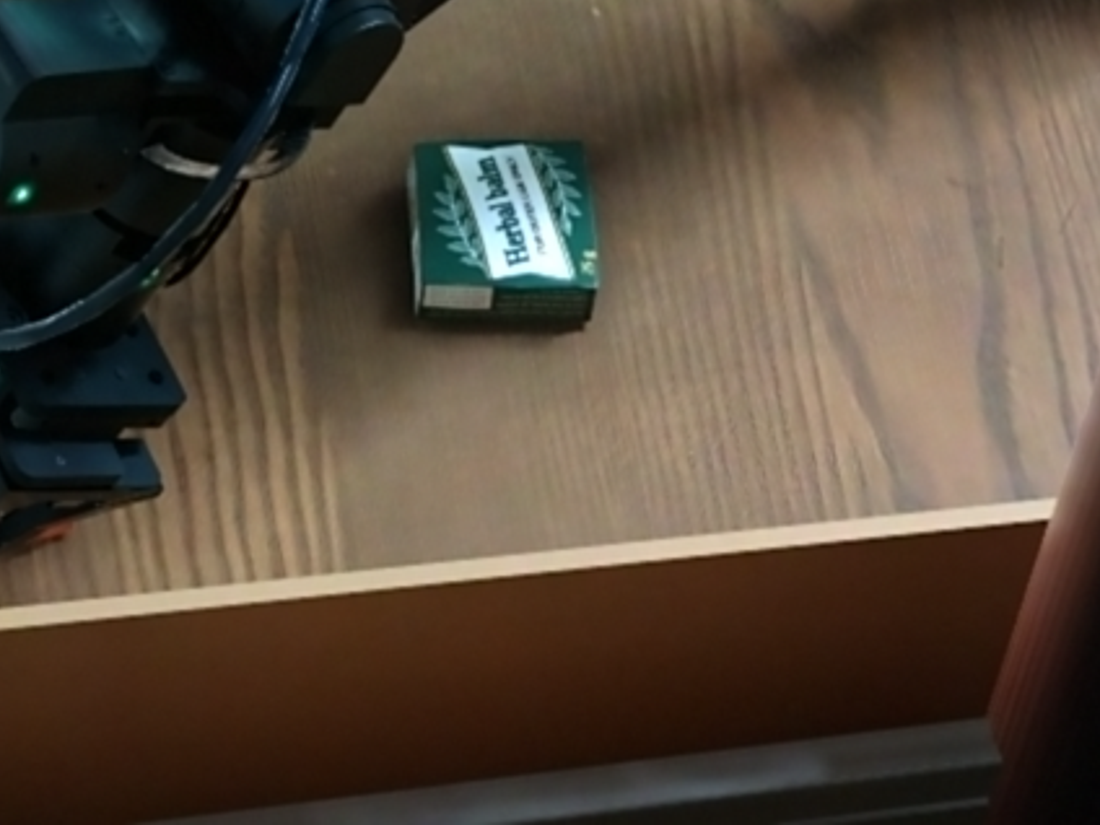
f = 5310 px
the dark green small box at pixel [525, 214] how wide
I need it in m. Just the number.
0.07
